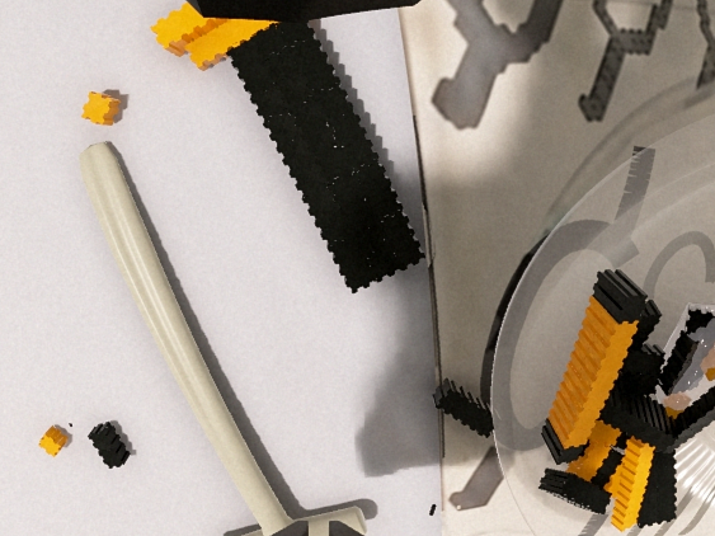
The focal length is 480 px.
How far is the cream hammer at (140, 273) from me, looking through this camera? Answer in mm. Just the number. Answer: 109
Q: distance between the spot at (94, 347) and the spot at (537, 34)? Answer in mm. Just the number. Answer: 143
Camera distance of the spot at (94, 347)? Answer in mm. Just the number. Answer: 119
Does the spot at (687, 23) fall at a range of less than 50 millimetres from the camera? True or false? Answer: false
